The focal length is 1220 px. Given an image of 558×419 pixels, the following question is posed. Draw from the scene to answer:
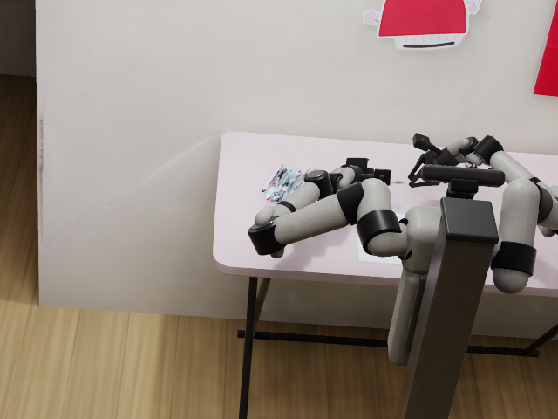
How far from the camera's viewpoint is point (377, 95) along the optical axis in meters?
3.483

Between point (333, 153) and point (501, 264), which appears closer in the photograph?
point (501, 264)

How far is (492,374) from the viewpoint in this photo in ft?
12.871

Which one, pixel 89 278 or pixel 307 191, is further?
pixel 89 278

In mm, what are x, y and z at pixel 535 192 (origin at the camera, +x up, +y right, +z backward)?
(38, 572, -2717)

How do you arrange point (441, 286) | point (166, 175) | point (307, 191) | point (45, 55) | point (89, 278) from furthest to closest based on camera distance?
point (89, 278) > point (166, 175) > point (45, 55) > point (307, 191) > point (441, 286)

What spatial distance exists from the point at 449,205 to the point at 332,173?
24.40 inches

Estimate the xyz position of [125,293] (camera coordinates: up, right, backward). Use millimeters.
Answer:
(-272, -494, -3939)

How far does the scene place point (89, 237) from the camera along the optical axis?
3795mm

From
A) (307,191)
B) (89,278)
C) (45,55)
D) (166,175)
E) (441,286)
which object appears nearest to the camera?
(441,286)

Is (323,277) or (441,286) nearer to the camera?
(441,286)

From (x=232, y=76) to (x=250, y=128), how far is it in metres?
0.185

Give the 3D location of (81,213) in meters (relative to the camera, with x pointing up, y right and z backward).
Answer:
(-0.012, -0.605, -3.735)

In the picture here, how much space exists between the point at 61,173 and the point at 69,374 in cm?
62.1

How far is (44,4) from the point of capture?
3295 millimetres

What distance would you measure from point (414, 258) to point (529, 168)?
957mm

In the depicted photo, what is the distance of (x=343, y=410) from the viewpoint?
12.258 ft

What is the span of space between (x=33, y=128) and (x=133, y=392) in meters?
1.447

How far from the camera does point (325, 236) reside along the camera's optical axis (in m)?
3.196

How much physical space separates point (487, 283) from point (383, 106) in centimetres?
66.6

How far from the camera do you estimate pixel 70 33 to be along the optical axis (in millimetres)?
3350

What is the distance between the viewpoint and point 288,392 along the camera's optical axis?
12.381ft

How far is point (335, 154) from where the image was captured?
3.499 metres
